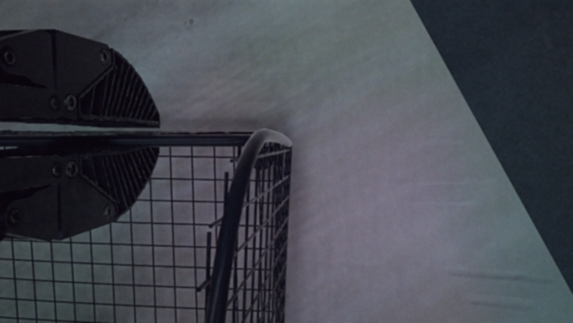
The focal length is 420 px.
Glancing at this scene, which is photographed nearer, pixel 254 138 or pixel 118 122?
pixel 254 138

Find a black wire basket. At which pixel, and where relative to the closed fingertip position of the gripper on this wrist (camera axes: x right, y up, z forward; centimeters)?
[255, 149], offset (6.0, -0.9, -7.5)

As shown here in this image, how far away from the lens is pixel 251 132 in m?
0.15

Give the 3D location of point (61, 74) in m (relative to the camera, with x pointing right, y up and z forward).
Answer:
(-0.063, 0.024, 0.120)

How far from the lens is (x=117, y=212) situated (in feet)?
0.49

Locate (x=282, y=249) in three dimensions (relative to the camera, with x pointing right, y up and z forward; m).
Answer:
(-0.002, -0.046, 0.222)

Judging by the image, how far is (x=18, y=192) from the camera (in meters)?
0.11

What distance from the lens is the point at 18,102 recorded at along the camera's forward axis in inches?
4.07

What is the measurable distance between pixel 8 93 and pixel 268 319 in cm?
13.5

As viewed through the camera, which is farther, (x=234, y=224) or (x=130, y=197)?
(x=130, y=197)

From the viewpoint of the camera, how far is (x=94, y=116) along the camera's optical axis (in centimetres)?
13.5

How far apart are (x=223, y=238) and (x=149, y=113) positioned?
0.341 feet

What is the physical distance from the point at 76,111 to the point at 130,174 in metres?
0.04

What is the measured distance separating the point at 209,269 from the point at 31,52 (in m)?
0.07

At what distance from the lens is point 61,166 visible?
119 mm

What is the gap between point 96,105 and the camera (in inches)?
5.49

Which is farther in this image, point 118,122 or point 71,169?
point 118,122

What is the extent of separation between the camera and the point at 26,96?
106mm
